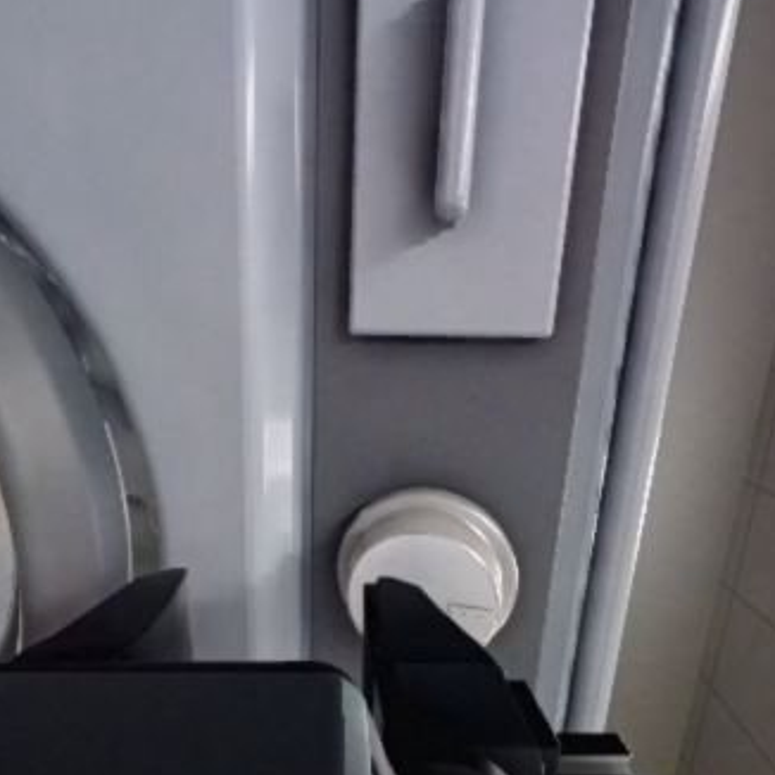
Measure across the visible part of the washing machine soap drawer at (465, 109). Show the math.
True size ≈ 5.0 cm
Endpoints: (354, 107), (579, 113)
Apparent size = √((579 − 354)² + (113 − 107)²) = 225 px
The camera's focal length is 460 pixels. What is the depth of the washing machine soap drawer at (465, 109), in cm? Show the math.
Distance from the camera = focal length × true size / apparent size = 460 × 5.0 / 225 = 10.2 cm
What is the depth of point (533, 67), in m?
0.099
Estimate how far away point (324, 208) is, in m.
0.120
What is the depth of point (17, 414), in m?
0.115
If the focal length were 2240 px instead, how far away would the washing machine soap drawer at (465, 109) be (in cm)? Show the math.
Distance from the camera = focal length × true size / apparent size = 2240 × 5.0 / 225 = 49.8 cm
